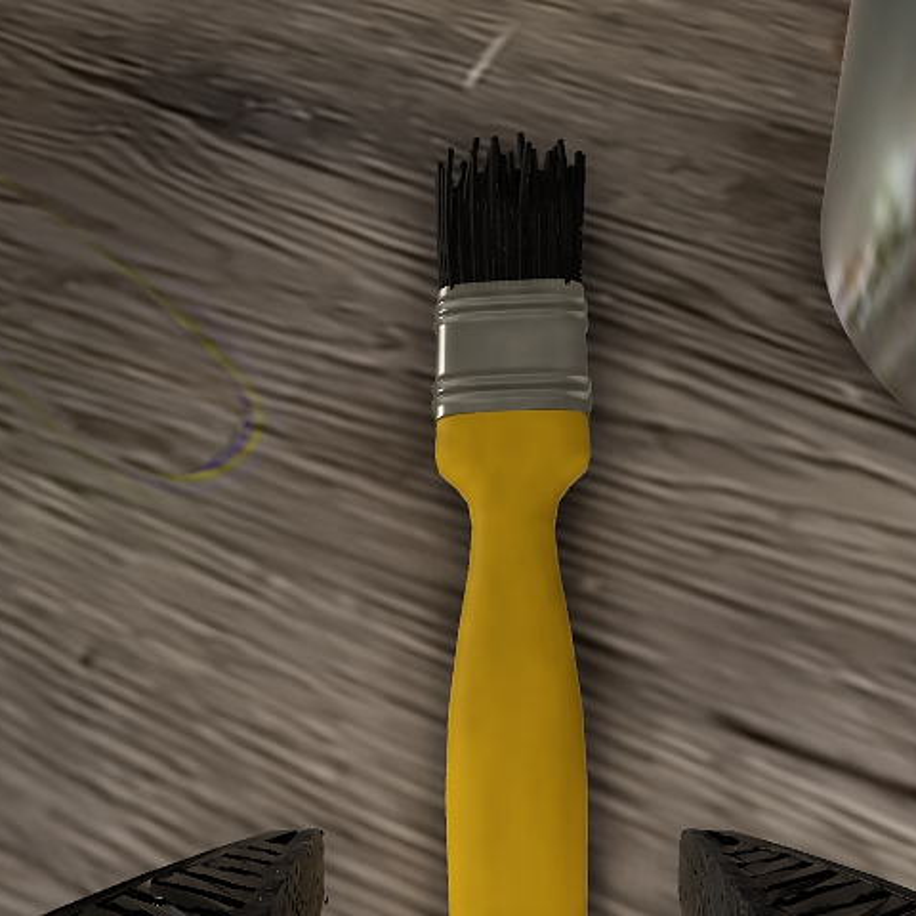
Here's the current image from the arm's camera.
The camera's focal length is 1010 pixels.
**Question:** need to line up on the spot at pixel (292, 497), how much each way
No need to be exact. Reply in plain English.
**Answer:** Move the gripper 3 cm left and 3 cm up.

**Question:** How far do I shift left or right to line up with the spot at pixel (369, 313)? No need to be exact. Reply in plain English.
**Answer:** 2 cm left or so.

**Question:** Moving forward 11 cm along where it's aimed, does the hand stay short of the yellow handled brush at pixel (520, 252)?
**Answer:** no

